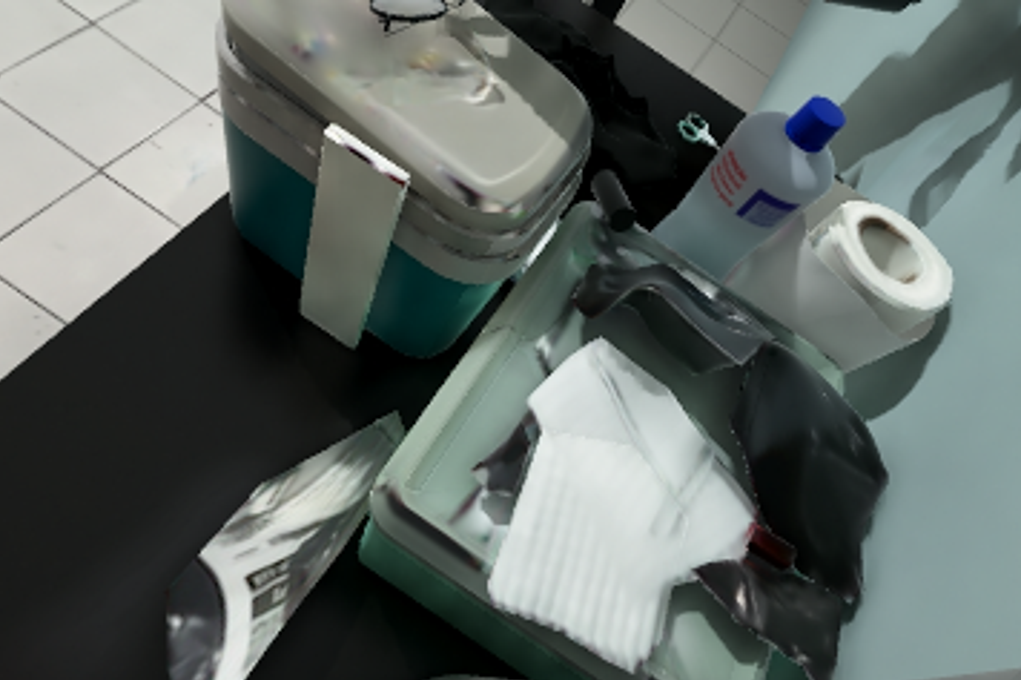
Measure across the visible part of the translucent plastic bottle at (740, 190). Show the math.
Physical size ≈ 7.6 cm
Endpoints: (708, 165), (784, 226)
Size in pixels = sqrt((784 - 708)^2 + (226 - 165)^2) = 97 px
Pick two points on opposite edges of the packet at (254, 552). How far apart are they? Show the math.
Physical size ≈ 7.2 cm
Endpoints: (221, 528), (309, 593)
Size in pixels = sqrt((309 - 221)^2 + (593 - 528)^2) = 109 px
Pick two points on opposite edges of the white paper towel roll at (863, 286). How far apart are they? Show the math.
Physical size ≈ 13.2 cm
Endpoints: (783, 227), (926, 332)
Size in pixels = sqrt((926 - 783)^2 + (332 - 227)^2) = 177 px
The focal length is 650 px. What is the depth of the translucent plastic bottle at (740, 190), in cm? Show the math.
Depth = focal length * physical size / size in pixels = 650 * 7.6 / 97 = 50.9 cm
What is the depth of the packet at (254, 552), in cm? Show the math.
Depth = focal length * physical size / size in pixels = 650 * 7.2 / 109 = 42.9 cm
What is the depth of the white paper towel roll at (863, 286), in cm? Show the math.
Depth = focal length * physical size / size in pixels = 650 * 13.2 / 177 = 48.5 cm
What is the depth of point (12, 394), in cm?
46.1
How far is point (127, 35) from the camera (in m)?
1.535
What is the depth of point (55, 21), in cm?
149.3
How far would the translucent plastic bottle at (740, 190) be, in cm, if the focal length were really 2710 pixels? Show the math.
Depth = focal length * physical size / size in pixels = 2710 * 7.6 / 97 = 212.3 cm
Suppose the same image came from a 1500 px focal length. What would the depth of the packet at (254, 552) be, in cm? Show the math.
Depth = focal length * physical size / size in pixels = 1500 * 7.2 / 109 = 99.1 cm
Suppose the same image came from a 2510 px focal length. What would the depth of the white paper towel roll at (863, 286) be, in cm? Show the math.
Depth = focal length * physical size / size in pixels = 2510 * 13.2 / 177 = 187.2 cm
